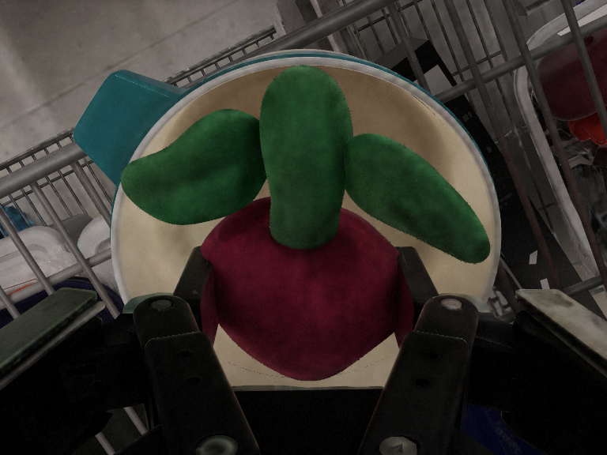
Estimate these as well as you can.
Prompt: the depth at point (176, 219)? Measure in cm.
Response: ~15.0 centimeters.

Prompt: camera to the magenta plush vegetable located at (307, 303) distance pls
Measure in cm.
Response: ~15.9 centimeters.

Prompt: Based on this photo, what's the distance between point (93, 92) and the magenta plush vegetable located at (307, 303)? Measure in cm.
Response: ~90.1 centimeters.

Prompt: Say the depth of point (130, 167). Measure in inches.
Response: ~5.6 inches.

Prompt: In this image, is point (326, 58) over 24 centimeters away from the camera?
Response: No.

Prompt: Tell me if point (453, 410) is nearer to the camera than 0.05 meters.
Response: No.

